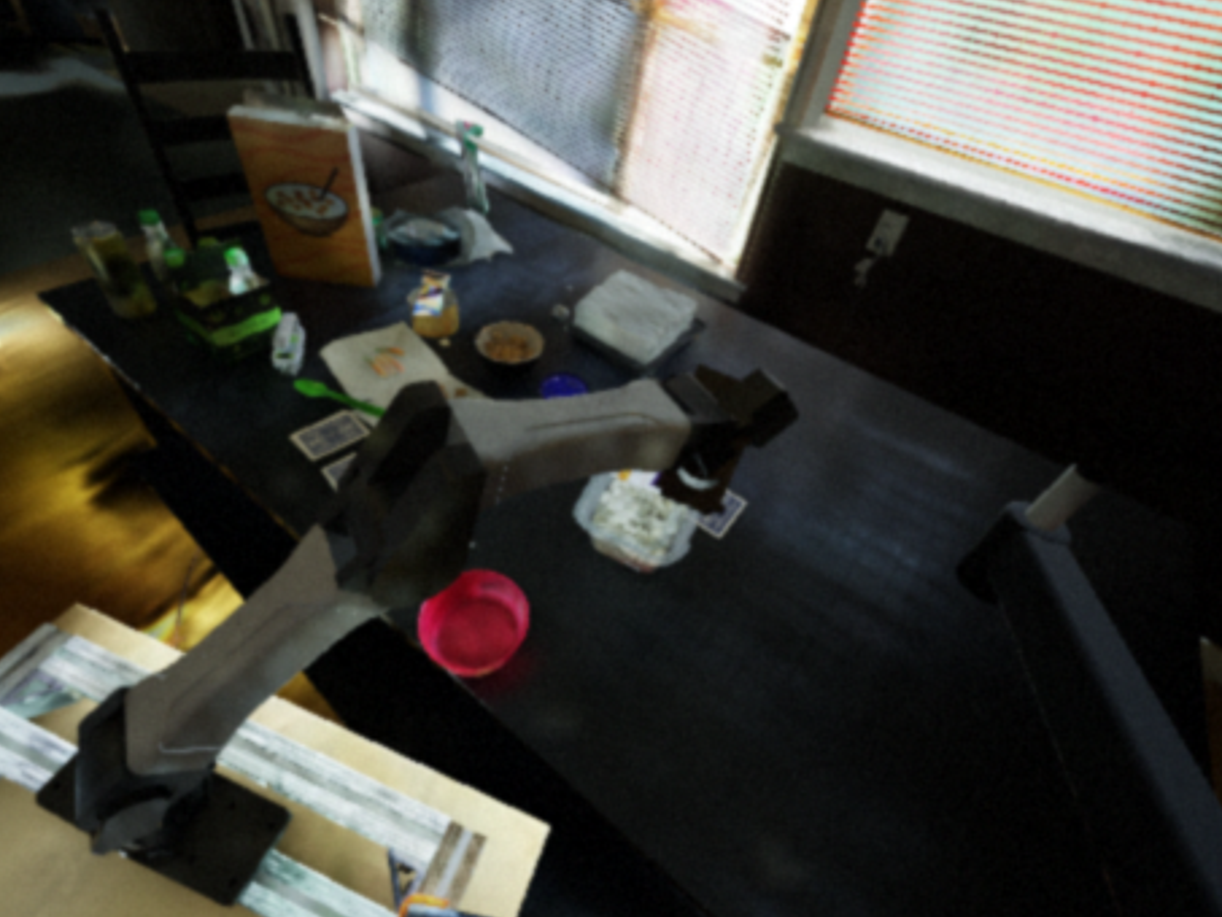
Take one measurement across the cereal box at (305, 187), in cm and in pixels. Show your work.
Actual size ≈ 20.5 cm
Edge pixels: (254, 197), (363, 178)
Size in the image = sqrt((363 - 254)^2 + (197 - 178)^2) = 111 px
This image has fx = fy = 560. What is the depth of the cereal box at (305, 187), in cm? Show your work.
Distance = focal length * actual size / size in the image = 560 * 20.5 / 111 = 103.4 cm
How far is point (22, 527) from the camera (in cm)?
145.5
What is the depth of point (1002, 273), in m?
1.381
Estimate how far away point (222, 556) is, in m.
1.007
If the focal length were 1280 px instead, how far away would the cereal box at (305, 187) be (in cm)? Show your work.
Distance = focal length * actual size / size in the image = 1280 * 20.5 / 111 = 236.4 cm
